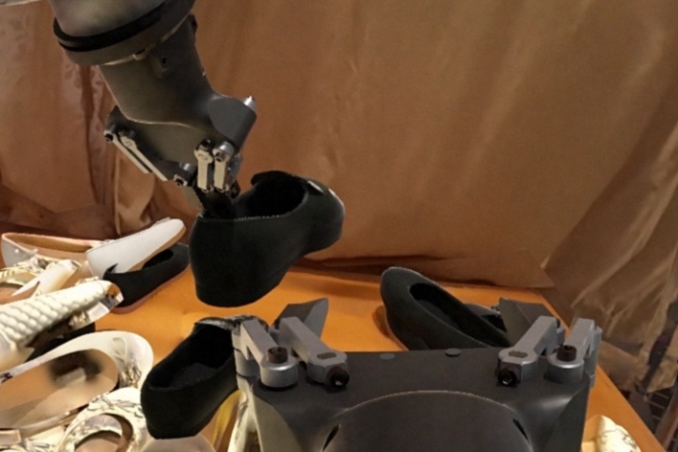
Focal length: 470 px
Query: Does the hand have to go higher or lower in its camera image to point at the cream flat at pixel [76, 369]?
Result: Down
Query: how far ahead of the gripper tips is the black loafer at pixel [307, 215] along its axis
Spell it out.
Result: One hundred forty millimetres
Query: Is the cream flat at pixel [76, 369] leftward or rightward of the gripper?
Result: Left
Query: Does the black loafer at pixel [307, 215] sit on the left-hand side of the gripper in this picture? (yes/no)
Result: Yes
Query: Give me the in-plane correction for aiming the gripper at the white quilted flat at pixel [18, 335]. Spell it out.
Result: Three hundred fifty-six millimetres to the left, then seventy-six millimetres down
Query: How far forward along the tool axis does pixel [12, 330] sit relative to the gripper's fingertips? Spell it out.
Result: Seventy-two millimetres
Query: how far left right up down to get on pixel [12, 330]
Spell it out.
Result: Three hundred fifty-nine millimetres to the left, then seventy-one millimetres down
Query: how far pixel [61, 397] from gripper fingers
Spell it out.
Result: Three hundred eighty-one millimetres
